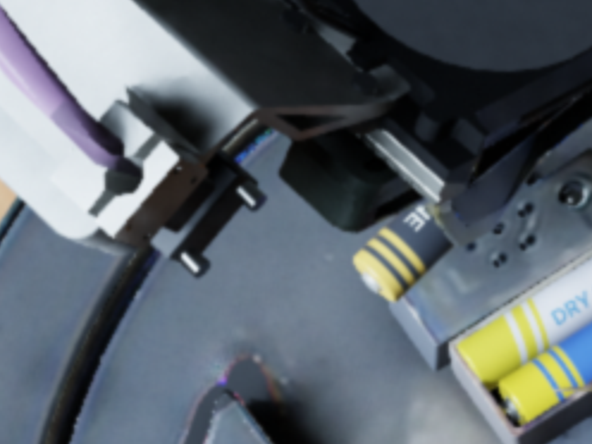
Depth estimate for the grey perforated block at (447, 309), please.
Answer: 1.100 m.
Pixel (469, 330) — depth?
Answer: 1.098 m.
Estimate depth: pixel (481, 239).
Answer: 1.106 m.
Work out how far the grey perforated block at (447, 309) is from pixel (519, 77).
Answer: 0.157 m.
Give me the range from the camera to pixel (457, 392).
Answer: 1.108 m.
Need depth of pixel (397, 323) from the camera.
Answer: 1.116 m.
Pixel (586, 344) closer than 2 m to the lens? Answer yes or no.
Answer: Yes.
